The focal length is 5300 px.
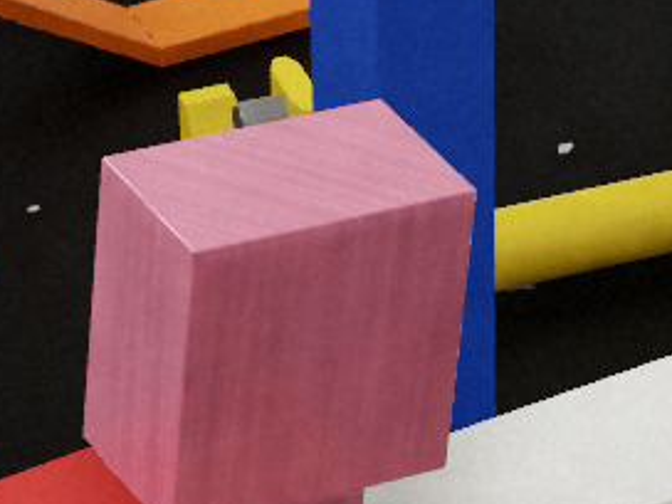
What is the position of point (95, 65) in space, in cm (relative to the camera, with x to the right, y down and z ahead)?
(-3.9, -3.0, 85.1)

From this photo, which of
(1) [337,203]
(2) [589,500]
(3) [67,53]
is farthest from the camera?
(3) [67,53]

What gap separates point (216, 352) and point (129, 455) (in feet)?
0.046

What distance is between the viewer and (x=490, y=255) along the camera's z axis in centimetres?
63.6

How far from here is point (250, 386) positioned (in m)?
0.373

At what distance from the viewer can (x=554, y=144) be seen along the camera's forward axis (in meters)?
0.829

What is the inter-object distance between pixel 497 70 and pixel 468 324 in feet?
0.693

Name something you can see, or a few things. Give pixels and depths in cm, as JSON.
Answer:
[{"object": "orange angular bar", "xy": [260, 1], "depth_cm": 85.7}]

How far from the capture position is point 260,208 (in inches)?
14.57

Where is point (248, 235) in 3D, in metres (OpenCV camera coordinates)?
(-0.006, -0.001, 0.367)

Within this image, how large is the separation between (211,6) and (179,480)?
0.485m

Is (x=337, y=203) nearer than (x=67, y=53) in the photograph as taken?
Yes

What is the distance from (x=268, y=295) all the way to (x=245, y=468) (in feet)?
0.047

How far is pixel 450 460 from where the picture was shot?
40.4 cm

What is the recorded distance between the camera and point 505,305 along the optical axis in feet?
2.602

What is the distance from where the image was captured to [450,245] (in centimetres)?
37.6

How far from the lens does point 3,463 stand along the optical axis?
764 mm
